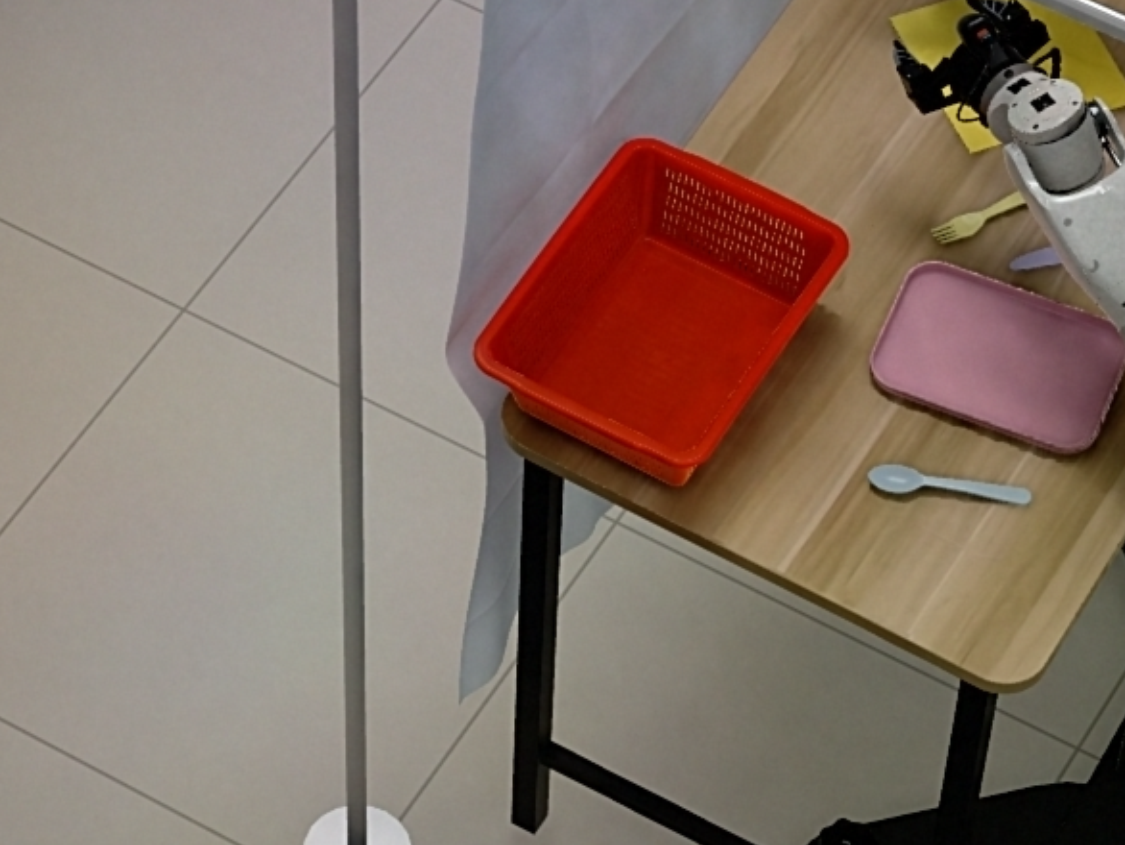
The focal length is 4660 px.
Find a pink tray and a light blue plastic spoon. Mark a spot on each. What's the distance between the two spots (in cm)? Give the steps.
Pink tray: pixel (1018, 342), depth ~ 464.2 cm
Light blue plastic spoon: pixel (889, 479), depth ~ 454.1 cm
Difference in the image plane ~ 19.3 cm
Depth difference = 464.2 - 454.1 = 10.1 cm
Total distance = sqrt(difference in the image plane**2 + depth difference**2) = sqrt(19.3**2 + 10.1**2) = 21.8 cm
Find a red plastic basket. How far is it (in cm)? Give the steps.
Position in the image: (649, 317)
Edge pixels: (568, 432), (745, 178)
Size in pixels = sqrt((745 - 568)**2 + (432 - 178)**2) = 310 px
Actual size ~ 32.2 cm
Distance from the camera = focal length * actual size / size in pixels = 4660 * 32.2 / 310 = 484.0 cm
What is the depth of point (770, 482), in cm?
454.0
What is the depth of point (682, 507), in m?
4.52
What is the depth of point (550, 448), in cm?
456.1
